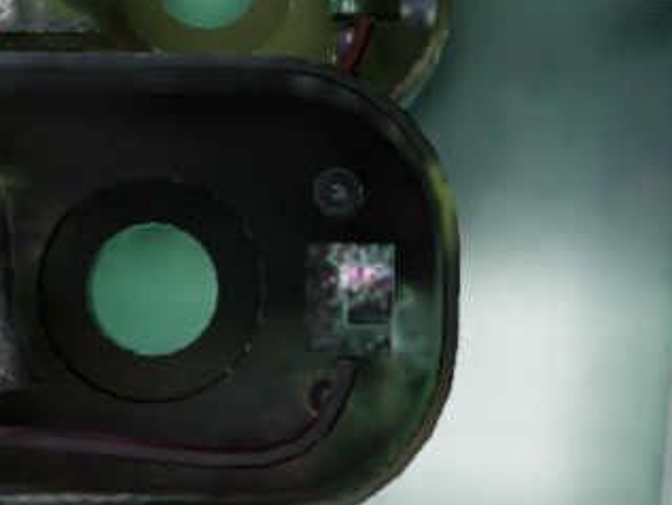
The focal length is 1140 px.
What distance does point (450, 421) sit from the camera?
9.48 inches

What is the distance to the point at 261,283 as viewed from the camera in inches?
7.53

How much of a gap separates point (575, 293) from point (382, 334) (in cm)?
7.4

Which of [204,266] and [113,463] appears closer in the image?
[113,463]

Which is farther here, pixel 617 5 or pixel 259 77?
pixel 617 5

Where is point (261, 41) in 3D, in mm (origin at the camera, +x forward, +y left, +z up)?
(240, 15, 44)

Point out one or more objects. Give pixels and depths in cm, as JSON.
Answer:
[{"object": "black casing", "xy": [304, 189], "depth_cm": 19.0}]

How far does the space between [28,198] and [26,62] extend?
26 millimetres

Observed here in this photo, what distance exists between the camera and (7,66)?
6.95 inches

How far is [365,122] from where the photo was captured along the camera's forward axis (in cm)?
19.0

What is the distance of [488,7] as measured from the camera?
0.794 ft

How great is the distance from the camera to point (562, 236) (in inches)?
9.46

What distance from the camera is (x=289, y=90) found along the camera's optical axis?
7.33 inches

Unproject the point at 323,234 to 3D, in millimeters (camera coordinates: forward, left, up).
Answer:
(189, 2, 3)

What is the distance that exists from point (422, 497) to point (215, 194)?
0.088 meters

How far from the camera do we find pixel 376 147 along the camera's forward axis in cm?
18.9

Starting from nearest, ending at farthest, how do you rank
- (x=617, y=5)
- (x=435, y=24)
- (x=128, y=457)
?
1. (x=128, y=457)
2. (x=435, y=24)
3. (x=617, y=5)

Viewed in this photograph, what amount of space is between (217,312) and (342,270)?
0.080ft
